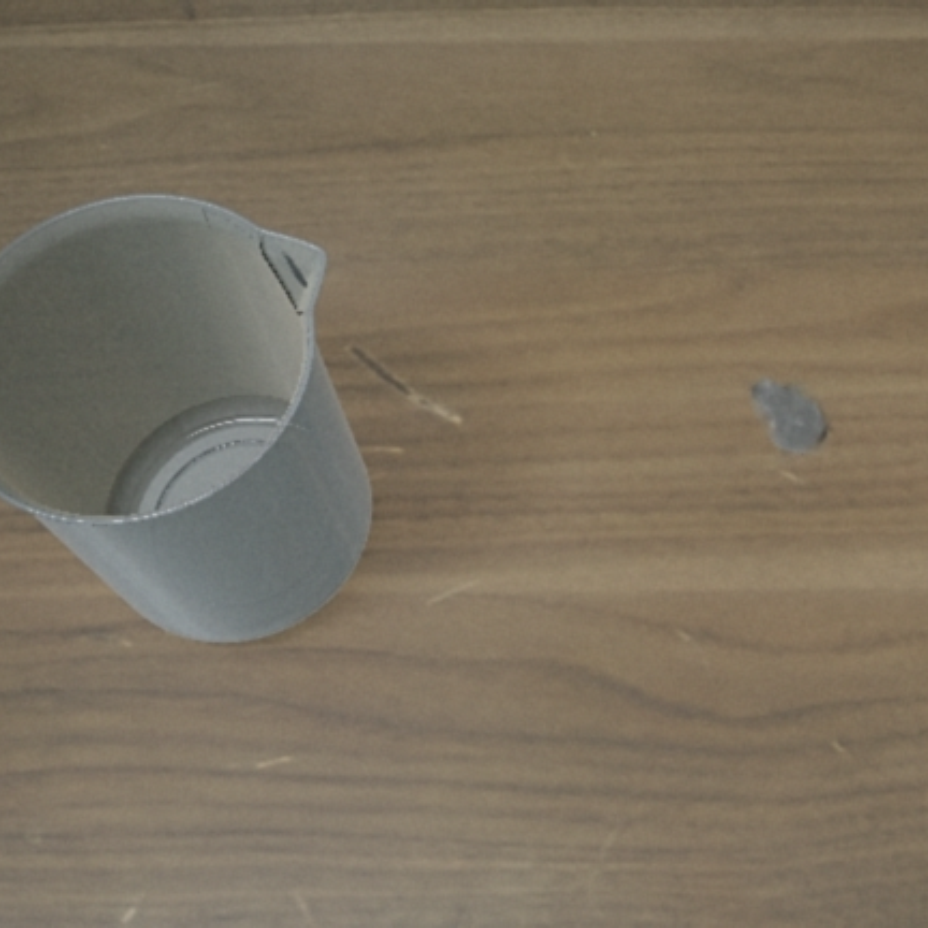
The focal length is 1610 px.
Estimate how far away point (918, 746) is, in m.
0.394
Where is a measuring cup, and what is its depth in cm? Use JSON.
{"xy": [142, 383], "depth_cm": 40.1}
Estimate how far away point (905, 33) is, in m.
0.484
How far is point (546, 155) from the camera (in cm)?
46.5
